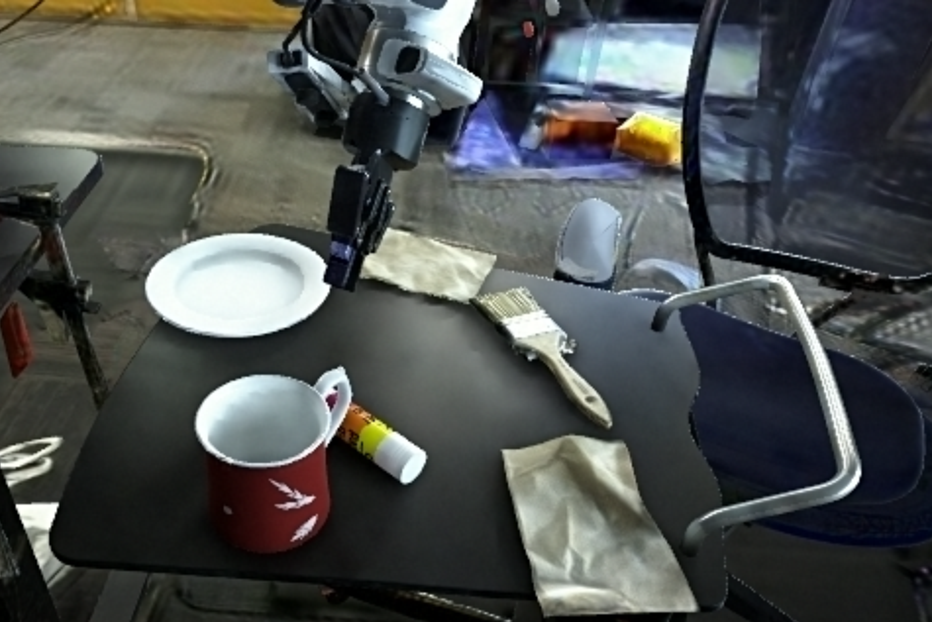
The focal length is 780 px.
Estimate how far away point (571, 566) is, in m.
0.561
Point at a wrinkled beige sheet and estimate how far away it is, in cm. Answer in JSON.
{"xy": [579, 564], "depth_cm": 56.1}
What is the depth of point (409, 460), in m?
0.607
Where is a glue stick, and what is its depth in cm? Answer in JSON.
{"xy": [369, 432], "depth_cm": 62.9}
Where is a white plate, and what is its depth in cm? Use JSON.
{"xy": [287, 293], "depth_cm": 82.4}
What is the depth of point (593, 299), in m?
0.837
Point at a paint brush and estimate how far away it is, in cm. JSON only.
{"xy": [522, 320], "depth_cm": 77.8}
